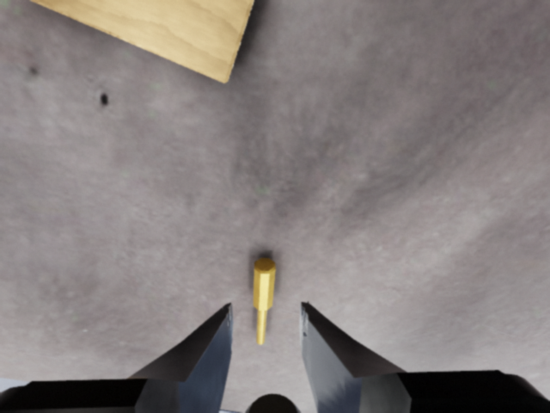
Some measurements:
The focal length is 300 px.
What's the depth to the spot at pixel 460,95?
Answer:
Approximately 12.0 centimetres
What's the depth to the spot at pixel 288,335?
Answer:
Approximately 21.5 centimetres
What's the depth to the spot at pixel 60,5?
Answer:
Approximately 8.4 centimetres
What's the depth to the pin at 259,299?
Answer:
Approximately 17.1 centimetres
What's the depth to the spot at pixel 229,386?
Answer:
Approximately 25.7 centimetres
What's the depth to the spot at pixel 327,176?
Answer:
Approximately 13.9 centimetres
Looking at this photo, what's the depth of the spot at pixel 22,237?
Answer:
Approximately 15.4 centimetres
